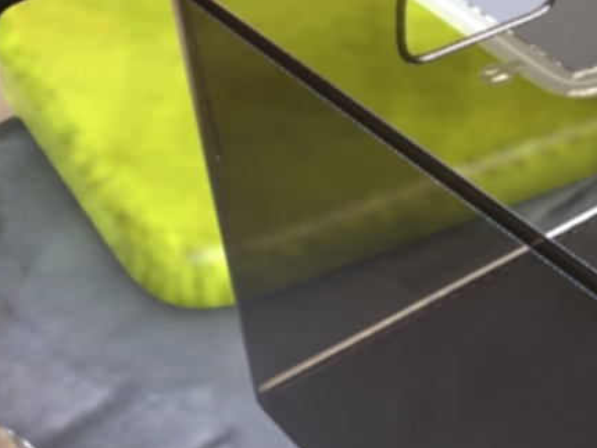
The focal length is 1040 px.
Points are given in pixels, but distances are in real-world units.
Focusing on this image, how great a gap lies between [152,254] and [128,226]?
1.5 centimetres

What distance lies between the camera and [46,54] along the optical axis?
0.419 metres

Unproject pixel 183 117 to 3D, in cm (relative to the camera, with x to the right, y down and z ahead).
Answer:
(-4.2, -3.9, 38.2)

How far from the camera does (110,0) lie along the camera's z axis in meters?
0.455

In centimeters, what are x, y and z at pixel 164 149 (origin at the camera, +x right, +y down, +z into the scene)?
(-4.7, -2.6, 36.6)

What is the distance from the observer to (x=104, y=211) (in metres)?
0.352

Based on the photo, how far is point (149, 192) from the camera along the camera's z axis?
13.64 inches

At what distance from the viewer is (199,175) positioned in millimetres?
353

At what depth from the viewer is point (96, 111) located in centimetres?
38.6

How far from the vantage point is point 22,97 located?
41.3 centimetres

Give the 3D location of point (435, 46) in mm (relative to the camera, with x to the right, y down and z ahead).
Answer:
(55, -71, 420)

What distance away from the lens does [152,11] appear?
44.6 cm

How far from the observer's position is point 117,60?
0.414 meters
